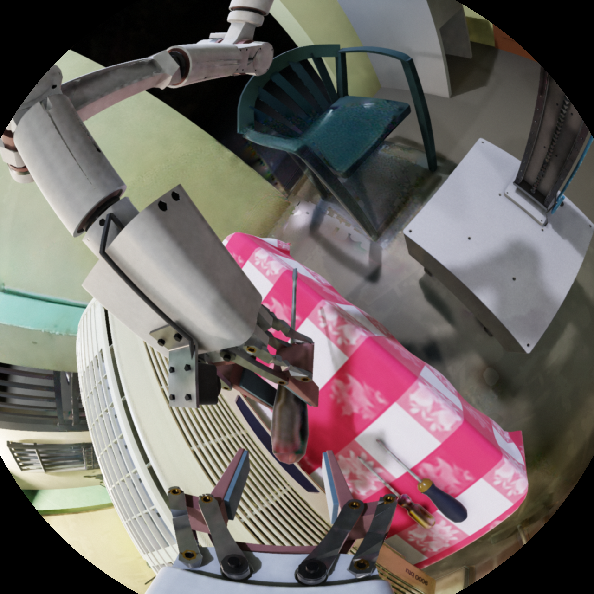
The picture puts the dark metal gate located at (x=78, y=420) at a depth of 97 centimetres.
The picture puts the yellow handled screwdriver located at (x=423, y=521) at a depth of 19 centimetres.
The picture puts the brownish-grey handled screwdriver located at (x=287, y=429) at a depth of 18 centimetres.
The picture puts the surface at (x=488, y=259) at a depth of 51 centimetres.
